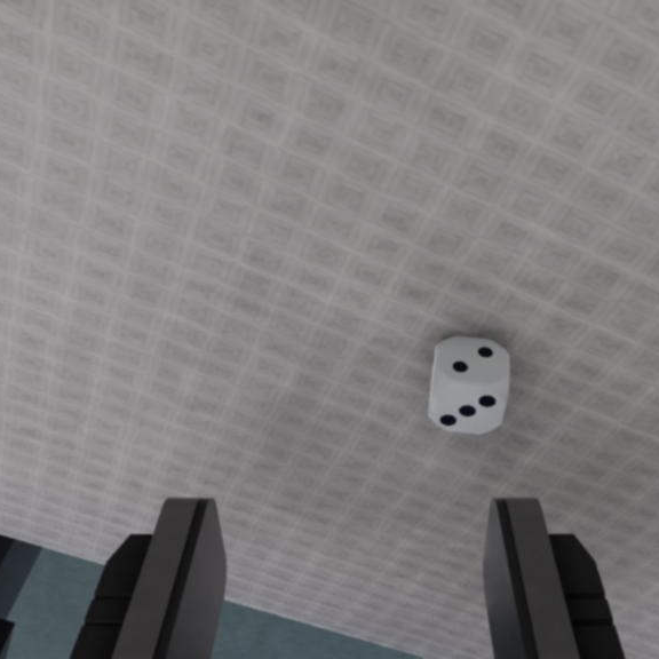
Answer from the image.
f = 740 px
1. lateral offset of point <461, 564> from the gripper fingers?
The TCP must translate sideways to align with point <461, 564>, by 3 centimeters right.
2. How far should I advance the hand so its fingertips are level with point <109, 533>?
The forward distance from the fingertips along the gripper's axis to point <109, 533> is 9 centimeters.
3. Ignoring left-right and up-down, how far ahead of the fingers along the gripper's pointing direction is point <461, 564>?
The remaining forward travel before the fingers are even with point <461, 564> is 8 centimeters.
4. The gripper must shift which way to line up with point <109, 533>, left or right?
Point <109, 533> is positioned to the gripper's left.
